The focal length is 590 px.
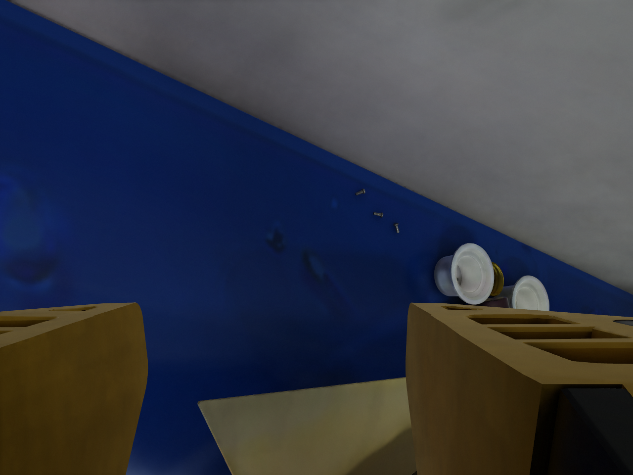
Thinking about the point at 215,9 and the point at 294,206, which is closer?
the point at 215,9

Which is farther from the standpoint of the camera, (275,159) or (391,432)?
(275,159)

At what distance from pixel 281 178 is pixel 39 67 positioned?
0.542 feet

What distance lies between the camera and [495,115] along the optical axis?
356 mm

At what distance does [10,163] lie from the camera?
0.326 meters

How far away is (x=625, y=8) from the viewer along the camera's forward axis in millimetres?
254

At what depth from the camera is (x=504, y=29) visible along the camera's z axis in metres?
0.282

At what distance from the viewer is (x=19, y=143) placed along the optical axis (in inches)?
12.97

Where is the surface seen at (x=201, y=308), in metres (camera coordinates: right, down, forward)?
(-0.072, 0.045, 0.374)

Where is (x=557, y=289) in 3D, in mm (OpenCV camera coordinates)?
(232, 50, 573)

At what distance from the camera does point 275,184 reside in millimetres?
416

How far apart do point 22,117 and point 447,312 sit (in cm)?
32.1

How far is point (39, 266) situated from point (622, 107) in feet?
1.083

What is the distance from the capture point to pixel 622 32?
269 mm

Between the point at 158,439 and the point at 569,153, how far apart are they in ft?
1.018

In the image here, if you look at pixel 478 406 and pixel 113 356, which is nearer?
pixel 478 406

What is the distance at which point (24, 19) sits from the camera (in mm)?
340

